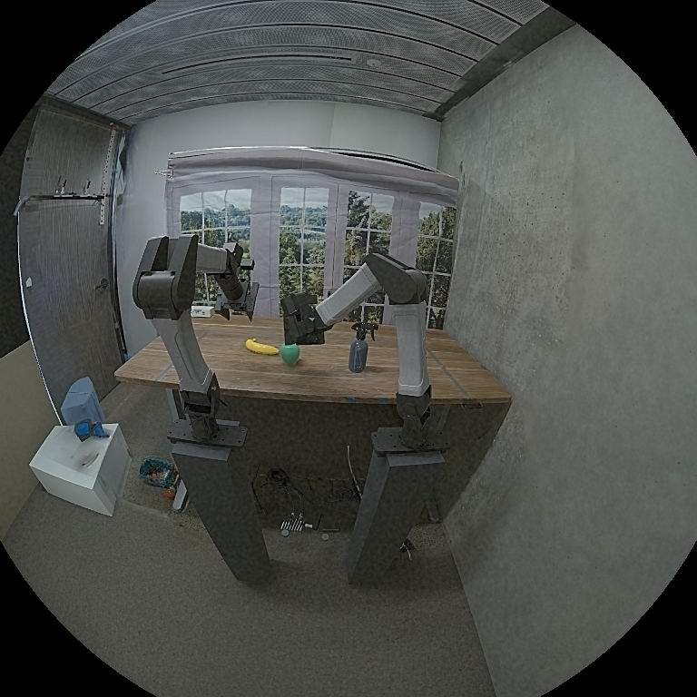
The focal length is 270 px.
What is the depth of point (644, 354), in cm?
37.5
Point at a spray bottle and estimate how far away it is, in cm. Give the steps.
Position in the image: (357, 352)
Edges: (356, 372), (359, 339)
Size in the image = sqrt((359 - 356)^2 + (372 - 339)^2) = 33 px
Real size: about 11.8 cm
Distance = focal length * real size / size in the image = 270 * 11.8 / 33 = 96.5 cm
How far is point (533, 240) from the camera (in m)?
0.81
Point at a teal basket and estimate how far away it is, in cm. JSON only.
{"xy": [156, 480], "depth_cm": 118.9}
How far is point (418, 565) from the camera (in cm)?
100.8
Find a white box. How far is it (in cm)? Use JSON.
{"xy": [80, 465], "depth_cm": 87.5}
